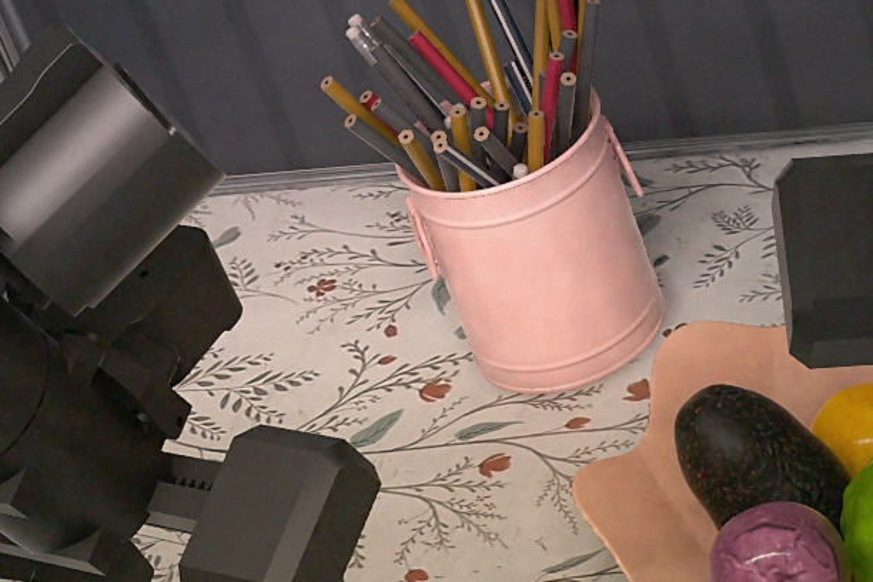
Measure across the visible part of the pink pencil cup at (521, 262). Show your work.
Actual span ≈ 9.1 cm
Endpoints: (448, 291), (635, 218)
Span in pixels = sqrt((635 - 448)^2 + (291 - 218)^2) = 201 px
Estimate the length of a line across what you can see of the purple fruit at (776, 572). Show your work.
Actual span ≈ 5.3 cm
Endpoints: (707, 572), (849, 572)
Span in pixels = 849 - 707 = 142 px
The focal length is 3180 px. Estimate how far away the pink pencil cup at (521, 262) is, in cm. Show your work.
Distance = focal length * actual span / span in pixels = 3180 * 9.1 / 201 = 144.0 cm
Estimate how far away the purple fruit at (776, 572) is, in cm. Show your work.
Distance = focal length * actual span / span in pixels = 3180 * 5.3 / 142 = 118.7 cm
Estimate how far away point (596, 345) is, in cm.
144.3
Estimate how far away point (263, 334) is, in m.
1.58
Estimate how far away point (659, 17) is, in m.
1.59
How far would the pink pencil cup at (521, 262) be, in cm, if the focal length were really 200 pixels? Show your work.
Distance = focal length * actual span / span in pixels = 200 * 9.1 / 201 = 9.1 cm
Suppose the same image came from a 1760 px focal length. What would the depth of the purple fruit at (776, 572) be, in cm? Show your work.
Distance = focal length * actual span / span in pixels = 1760 * 5.3 / 142 = 65.7 cm
